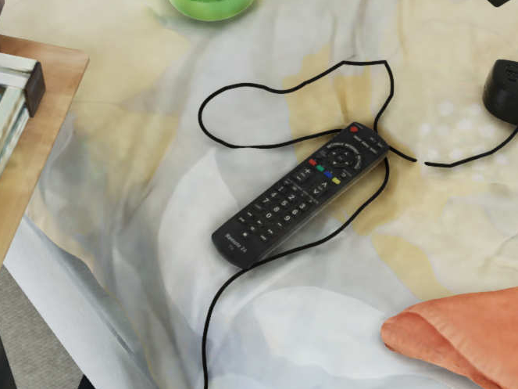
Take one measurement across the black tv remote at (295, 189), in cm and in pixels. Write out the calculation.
True size: about 5.2 cm
Edge pixels: (284, 175), (315, 214)
Apparent size = sqrt((315 - 284)^2 + (214 - 175)^2) = 50 px
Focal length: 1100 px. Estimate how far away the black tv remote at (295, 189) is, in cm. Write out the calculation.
Depth = focal length * true size / apparent size = 1100 * 5.2 / 50 = 114.4 cm
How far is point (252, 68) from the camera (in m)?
1.183
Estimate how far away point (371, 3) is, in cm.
125.0
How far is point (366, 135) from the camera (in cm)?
112.0
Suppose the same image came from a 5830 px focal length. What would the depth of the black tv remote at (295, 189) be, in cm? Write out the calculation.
Depth = focal length * true size / apparent size = 5830 * 5.2 / 50 = 606.3 cm
